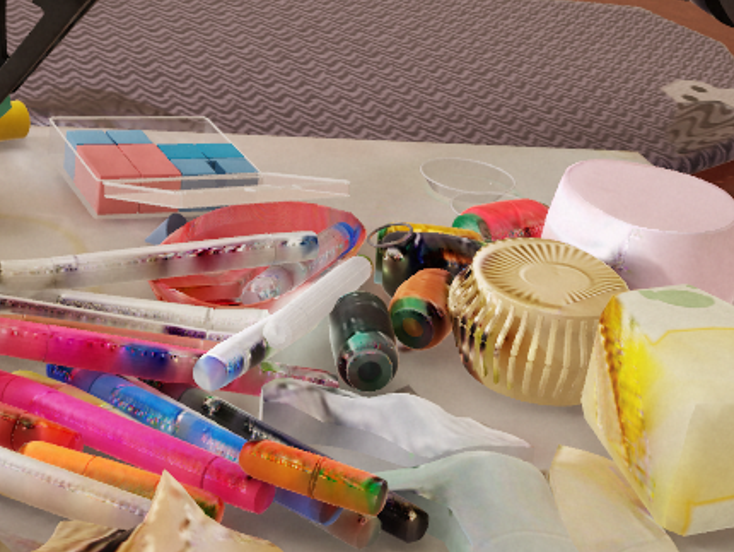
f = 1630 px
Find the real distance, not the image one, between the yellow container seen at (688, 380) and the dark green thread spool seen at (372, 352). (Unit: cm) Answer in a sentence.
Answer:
The distance separating the yellow container seen at (688, 380) and the dark green thread spool seen at (372, 352) is roughly 13.2cm.
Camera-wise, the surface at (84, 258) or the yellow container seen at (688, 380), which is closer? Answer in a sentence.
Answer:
The surface at (84, 258) and the yellow container seen at (688, 380) differ in depth, and the closer of them is the yellow container seen at (688, 380).
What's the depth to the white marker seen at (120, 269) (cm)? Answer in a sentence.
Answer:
The white marker seen at (120, 269) has a depth from the camera of 68.2cm.
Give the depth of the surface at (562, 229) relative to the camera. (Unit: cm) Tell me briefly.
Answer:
The surface at (562, 229) appears at a camera distance of 75.1cm.
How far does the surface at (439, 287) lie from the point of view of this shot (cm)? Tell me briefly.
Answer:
The camera is separated from the surface at (439, 287) by 70.2cm.
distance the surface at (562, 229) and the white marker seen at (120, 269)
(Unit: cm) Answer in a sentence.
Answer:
The segment joining the surface at (562, 229) and the white marker seen at (120, 269) has a length of 20.5cm.
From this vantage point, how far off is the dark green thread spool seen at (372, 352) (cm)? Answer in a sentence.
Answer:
The depth of the dark green thread spool seen at (372, 352) is 64.3cm.
